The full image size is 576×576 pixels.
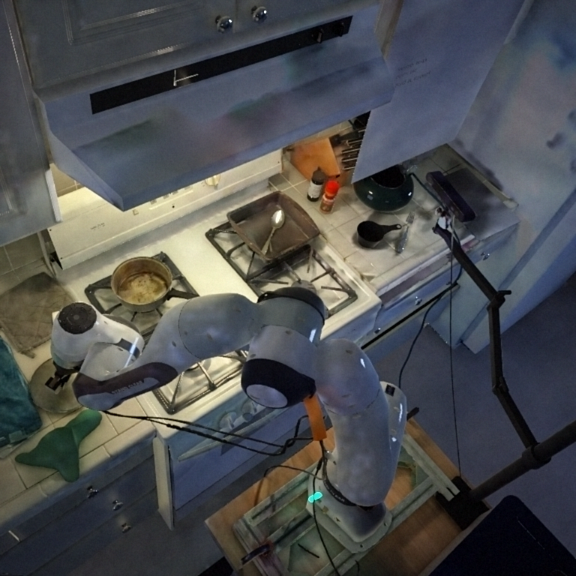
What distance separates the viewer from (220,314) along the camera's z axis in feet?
2.99

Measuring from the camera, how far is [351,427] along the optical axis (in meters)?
1.00

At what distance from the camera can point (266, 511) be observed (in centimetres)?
135.0

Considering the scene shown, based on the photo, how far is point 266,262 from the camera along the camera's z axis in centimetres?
169.7

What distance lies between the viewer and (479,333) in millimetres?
2571

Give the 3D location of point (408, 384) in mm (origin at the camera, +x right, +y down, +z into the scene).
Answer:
(558, 447, 2628)

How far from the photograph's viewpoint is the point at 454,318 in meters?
2.63

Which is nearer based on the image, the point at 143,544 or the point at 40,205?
the point at 40,205

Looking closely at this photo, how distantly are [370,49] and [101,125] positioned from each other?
63.6 centimetres

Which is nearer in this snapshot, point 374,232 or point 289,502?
point 289,502

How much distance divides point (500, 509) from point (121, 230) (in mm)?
1174

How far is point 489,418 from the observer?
8.509 ft

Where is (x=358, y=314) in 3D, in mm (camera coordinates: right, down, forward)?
(208, 79, 1681)

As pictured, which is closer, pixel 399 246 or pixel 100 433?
pixel 100 433

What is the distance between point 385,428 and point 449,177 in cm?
131.9

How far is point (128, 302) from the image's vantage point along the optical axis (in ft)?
4.92

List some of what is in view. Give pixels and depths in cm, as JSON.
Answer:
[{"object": "dark baking pan", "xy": [257, 214], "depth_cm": 182.6}, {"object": "green cloth", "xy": [56, 448], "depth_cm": 126.4}, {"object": "pot", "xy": [142, 297], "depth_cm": 158.0}]

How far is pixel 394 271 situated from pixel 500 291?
46.9 cm
